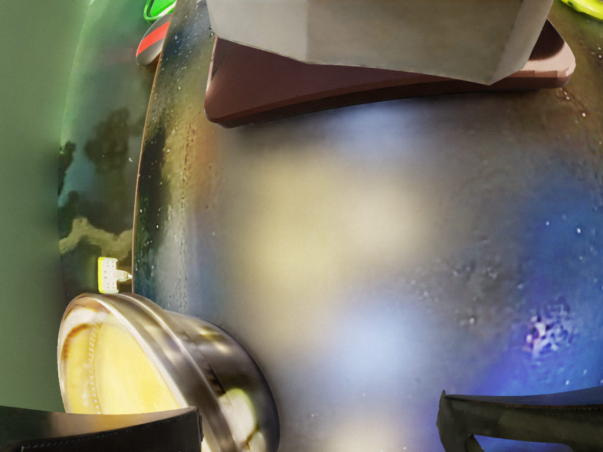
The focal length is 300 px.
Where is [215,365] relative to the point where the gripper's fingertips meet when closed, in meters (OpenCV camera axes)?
(-0.080, 0.055, 0.150)

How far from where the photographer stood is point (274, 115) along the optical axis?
0.907ft

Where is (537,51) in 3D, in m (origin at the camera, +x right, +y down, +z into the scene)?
(0.176, -0.130, 0.150)

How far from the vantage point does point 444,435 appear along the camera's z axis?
7.2 centimetres

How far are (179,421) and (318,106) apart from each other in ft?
0.828

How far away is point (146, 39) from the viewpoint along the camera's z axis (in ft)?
3.577

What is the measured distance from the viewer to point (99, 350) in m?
0.309

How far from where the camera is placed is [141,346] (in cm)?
18.5

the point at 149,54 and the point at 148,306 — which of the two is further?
the point at 149,54

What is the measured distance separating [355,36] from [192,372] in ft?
0.755

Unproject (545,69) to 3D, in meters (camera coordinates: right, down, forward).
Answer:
(0.177, -0.114, 0.148)

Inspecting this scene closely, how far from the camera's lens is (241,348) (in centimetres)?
29.3

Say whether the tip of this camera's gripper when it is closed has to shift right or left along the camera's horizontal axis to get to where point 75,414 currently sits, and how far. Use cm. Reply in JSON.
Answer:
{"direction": "left", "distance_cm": 5.0}

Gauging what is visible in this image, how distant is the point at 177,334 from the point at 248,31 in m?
0.241

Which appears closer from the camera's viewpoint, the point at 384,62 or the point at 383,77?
the point at 384,62

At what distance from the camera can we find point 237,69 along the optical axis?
288mm

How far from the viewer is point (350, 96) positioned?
9.14 inches

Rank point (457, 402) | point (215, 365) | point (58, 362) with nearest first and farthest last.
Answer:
point (457, 402), point (215, 365), point (58, 362)

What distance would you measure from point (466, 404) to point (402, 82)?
214mm

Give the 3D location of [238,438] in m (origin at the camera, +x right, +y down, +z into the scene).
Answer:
(-0.047, 0.157, 0.183)

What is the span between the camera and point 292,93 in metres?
0.249

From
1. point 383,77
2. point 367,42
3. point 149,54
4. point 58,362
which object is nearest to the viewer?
point 367,42

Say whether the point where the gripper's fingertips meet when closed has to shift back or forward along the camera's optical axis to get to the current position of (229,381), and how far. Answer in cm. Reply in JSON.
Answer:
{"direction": "forward", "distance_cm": 14.9}

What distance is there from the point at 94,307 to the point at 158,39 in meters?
1.225

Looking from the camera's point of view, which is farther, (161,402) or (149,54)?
(149,54)

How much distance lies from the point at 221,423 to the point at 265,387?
0.316ft

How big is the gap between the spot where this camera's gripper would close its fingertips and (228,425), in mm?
146
